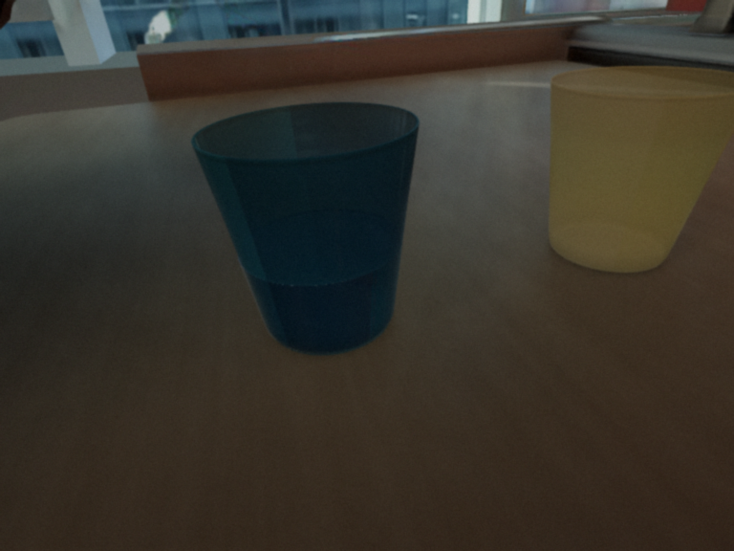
Input: I'd like the distance from the camera to the blue plastic cup at (x=329, y=266).
A) 147 mm
B) 41 mm
C) 63 mm
D) 96 mm
Output: A)
Input: What is the depth value of the yellow plastic cup at (x=619, y=137)?
A) 417 mm
B) 115 mm
C) 271 mm
D) 176 mm
Output: D)
Input: How far from the blue plastic cup at (x=329, y=266) is the yellow plastic cup at (x=619, y=137)?
A) 126 mm
B) 58 mm
Output: A)
Input: Work out how far the point at (x=10, y=11) is from the camera's viewpoint.
A) 342 mm
B) 617 mm
Output: A)
Input: I want to know how far the point at (x=0, y=20) is from the camera.
A) 1332 mm
B) 666 mm
C) 2666 mm
D) 333 mm
Output: D)
